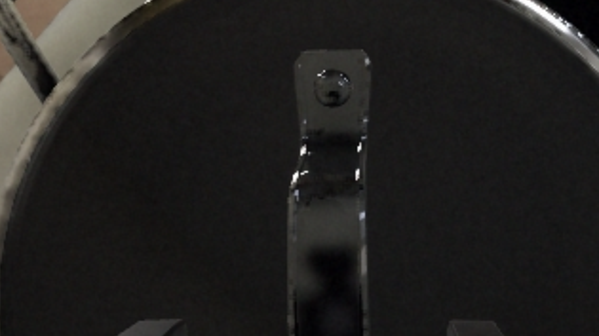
In the actual world, the saucepan at column 35, row 73 is how far from the spot at column 0, row 160, in inches? Round it.
5in
Which is closest to the camera between the spot at column 367, row 93 and the spot at column 337, row 331?
the spot at column 337, row 331
Say how far the spot at column 367, row 93 is from the spot at column 337, row 331. Use inches. Round it.
2in
From this vantage point, how far off is the saucepan at column 35, row 73, in inches? Round it.
7in
The spot at column 310, row 76 is how far from the camera, in inches? Round it.
7in
Report the depth value at the spot at column 358, row 162. Use inches. Round it.
6in
Is the spot at column 0, row 160 or the spot at column 345, row 251 the nearer one?
the spot at column 345, row 251
